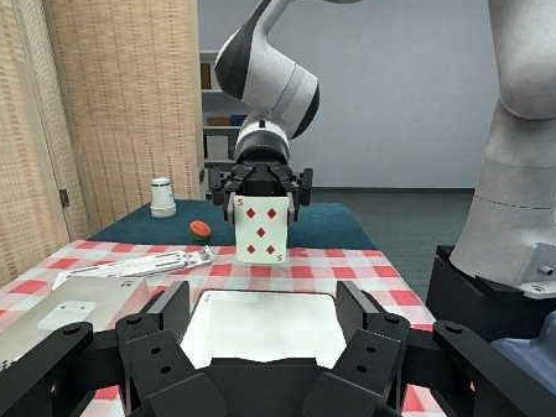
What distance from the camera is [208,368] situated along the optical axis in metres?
0.075

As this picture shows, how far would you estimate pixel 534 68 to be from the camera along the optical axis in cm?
36.5

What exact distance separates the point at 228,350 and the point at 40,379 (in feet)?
1.031

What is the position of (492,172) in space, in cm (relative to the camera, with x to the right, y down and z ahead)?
(36.5, -6.2, 48.4)

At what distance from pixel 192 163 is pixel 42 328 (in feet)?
2.532

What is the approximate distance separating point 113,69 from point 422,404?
3.890ft

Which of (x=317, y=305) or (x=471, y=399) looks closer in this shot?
(x=471, y=399)

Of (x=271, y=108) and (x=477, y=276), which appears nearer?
(x=271, y=108)

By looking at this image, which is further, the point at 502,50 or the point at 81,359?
the point at 502,50

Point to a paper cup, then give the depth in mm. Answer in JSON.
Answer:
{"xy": [164, 189], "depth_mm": 801}

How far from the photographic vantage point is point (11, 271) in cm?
52.4

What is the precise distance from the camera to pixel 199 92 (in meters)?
0.941

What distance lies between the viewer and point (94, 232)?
1.062 metres

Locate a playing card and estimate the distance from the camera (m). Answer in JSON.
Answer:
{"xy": [258, 222], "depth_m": 0.287}

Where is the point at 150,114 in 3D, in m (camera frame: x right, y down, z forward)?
(-0.470, -0.345, 0.960)

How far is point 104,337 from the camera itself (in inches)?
3.71

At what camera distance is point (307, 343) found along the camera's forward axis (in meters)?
0.367

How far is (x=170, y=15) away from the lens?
871 mm

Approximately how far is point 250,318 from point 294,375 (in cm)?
35.7
